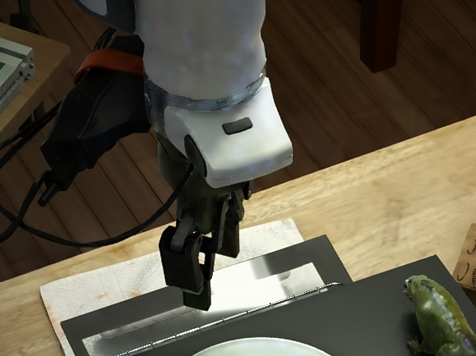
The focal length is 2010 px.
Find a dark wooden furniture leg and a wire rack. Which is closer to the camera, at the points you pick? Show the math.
Dark wooden furniture leg: at (376, 9), depth: about 353.0 cm
Wire rack: at (316, 289), depth: about 188.8 cm
Compare the depths: 188.8 < 353.0
Closer: wire rack
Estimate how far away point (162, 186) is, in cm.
342.4
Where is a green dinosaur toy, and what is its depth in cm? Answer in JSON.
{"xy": [442, 315], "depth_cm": 161.9}
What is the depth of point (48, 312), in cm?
197.1
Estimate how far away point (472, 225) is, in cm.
201.8
